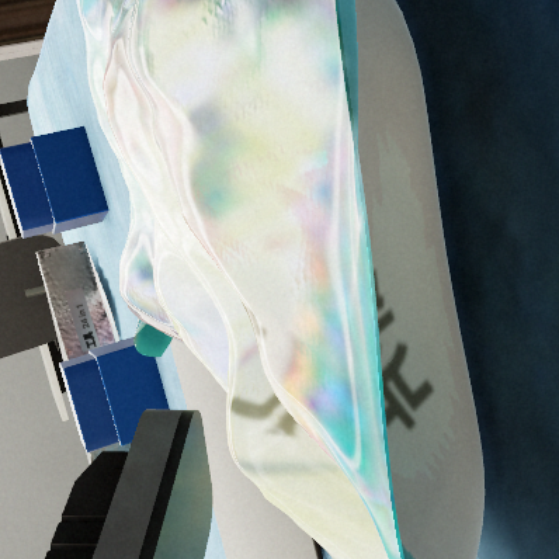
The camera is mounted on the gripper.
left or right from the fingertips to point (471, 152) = right
